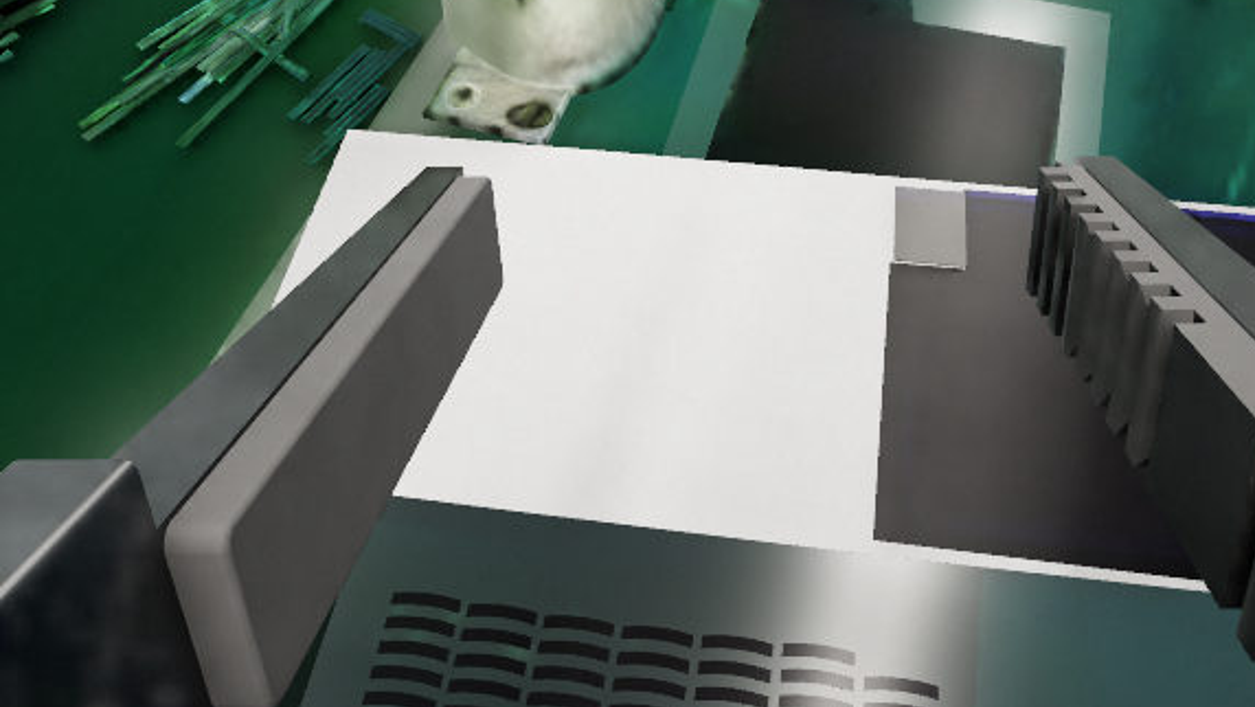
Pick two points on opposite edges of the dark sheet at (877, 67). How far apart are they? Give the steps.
True span ≈ 12.2 cm
Edges: (697, 51), (1103, 88)
Span in pixels = √((1103 - 697)² + (88 - 51)²) = 408 px
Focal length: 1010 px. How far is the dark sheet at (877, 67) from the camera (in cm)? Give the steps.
Distance from the camera = focal length · true span / span in pixels = 1010 · 12.2 / 408 = 30.2 cm
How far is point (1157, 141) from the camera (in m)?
0.29
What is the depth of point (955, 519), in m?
0.23
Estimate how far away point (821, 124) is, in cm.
29.5
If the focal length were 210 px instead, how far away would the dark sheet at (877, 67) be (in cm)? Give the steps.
Distance from the camera = focal length · true span / span in pixels = 210 · 12.2 / 408 = 6.3 cm
